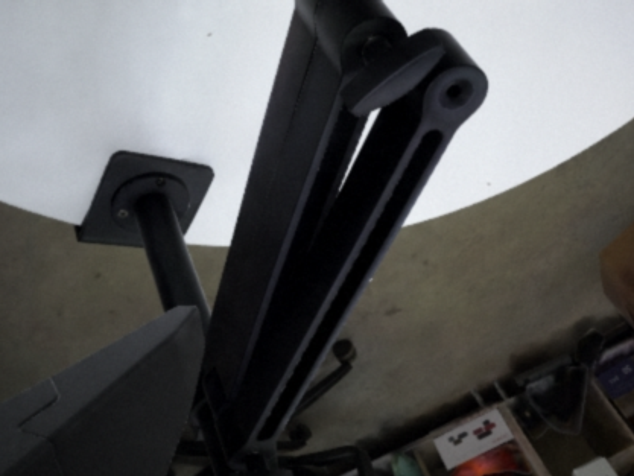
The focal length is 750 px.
* **lateral correction for the spot at pixel (446, 14):** Right
* **fingertips → the spot at pixel (230, 356):** 25 cm
* **end effector to the spot at pixel (193, 14) axial:** 35 cm
* **fingertips to the spot at pixel (446, 14) along approach axis:** 44 cm
